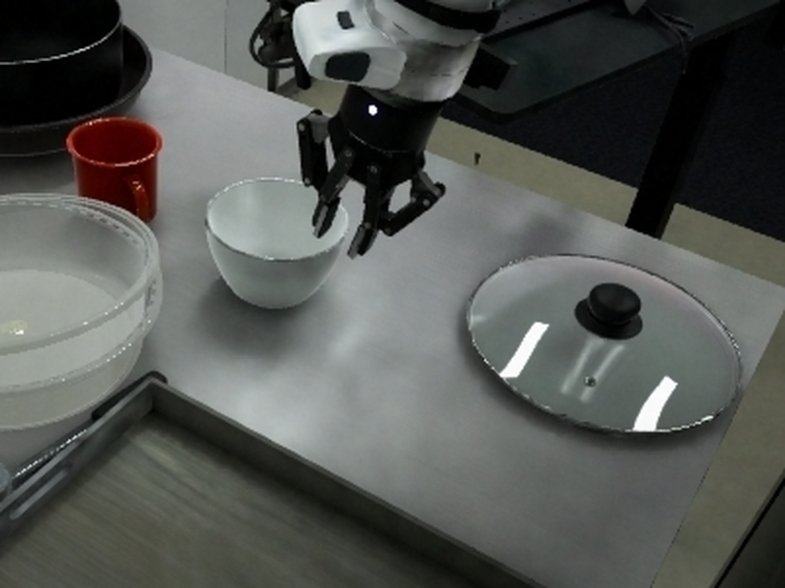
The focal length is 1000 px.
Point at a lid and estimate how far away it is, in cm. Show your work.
Location: (664, 356)
Edge pixels: (469, 301), (738, 391)
Span in the image = sqrt((738 - 469)^2 + (391 - 301)^2) = 284 px
True span ≈ 24.5 cm
Distance from the camera = focal length * true span / span in the image = 1000 * 24.5 / 284 = 86.3 cm
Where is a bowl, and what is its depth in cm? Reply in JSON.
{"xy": [73, 288], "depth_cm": 90.2}
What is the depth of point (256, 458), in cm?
77.2
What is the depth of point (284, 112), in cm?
119.2
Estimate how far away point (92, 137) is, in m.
0.998
